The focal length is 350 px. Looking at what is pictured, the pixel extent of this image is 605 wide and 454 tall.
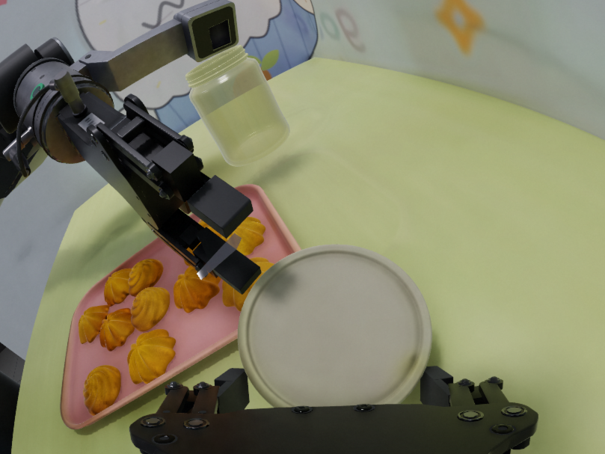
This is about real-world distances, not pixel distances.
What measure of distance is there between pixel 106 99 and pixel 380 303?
209mm

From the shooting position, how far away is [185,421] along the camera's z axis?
0.066 metres

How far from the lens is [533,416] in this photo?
0.054 metres

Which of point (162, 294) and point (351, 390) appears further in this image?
point (162, 294)

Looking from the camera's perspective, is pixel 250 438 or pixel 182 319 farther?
pixel 182 319

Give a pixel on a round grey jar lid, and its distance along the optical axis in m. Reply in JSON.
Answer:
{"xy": [333, 298], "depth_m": 0.141}

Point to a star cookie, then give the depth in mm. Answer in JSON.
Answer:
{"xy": [114, 334], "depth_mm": 245}

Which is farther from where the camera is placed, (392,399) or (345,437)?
(392,399)

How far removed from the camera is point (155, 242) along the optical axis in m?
0.329

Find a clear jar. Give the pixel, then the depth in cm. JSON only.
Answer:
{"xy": [227, 85], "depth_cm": 32.6}

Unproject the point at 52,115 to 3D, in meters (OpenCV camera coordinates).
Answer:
(-0.153, -0.069, 0.169)

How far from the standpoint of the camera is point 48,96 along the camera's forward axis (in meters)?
0.169

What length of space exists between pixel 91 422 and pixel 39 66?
260 mm

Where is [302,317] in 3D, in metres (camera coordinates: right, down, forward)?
(0.000, 0.036, 0.137)

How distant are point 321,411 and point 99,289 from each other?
335mm

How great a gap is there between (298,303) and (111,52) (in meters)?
0.230

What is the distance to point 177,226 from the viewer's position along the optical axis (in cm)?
18.4

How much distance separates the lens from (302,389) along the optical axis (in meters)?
0.121

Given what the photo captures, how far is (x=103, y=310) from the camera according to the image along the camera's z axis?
0.288 metres

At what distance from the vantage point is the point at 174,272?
28.8 cm

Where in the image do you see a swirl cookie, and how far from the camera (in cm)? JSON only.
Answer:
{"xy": [99, 383], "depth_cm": 20.6}
